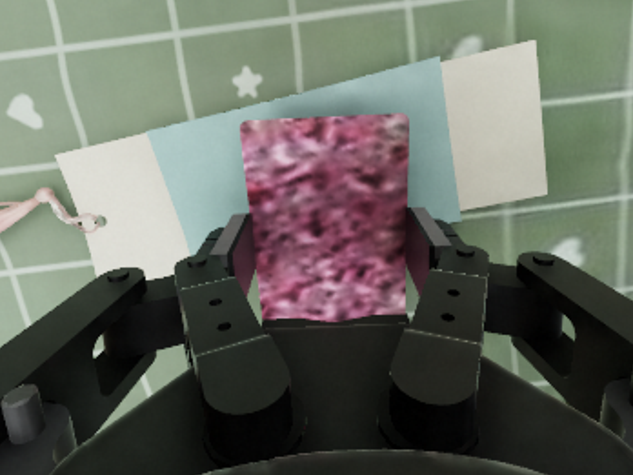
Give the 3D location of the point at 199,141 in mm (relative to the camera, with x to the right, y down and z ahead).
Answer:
(-50, -43, 178)

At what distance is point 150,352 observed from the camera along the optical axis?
11.5cm

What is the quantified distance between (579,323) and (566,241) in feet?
0.41

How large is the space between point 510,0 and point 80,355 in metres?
0.19

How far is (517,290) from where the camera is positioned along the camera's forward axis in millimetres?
108

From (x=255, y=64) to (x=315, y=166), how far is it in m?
0.06

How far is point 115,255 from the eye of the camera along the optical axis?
0.20 meters

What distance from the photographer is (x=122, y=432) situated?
0.07m

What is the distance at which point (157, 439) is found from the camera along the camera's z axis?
0.07 metres

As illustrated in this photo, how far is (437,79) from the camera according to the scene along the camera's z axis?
0.548 ft

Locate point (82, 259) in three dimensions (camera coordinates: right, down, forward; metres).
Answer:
(-0.107, 0.007, 0.203)

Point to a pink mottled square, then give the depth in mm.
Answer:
(342, 219), 156 mm

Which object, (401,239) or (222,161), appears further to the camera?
(222,161)

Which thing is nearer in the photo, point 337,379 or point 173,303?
point 337,379

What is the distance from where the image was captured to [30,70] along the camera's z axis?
0.555 ft

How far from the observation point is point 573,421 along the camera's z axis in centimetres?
6.6

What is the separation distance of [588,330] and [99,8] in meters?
0.19

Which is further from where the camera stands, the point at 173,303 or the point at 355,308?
the point at 355,308
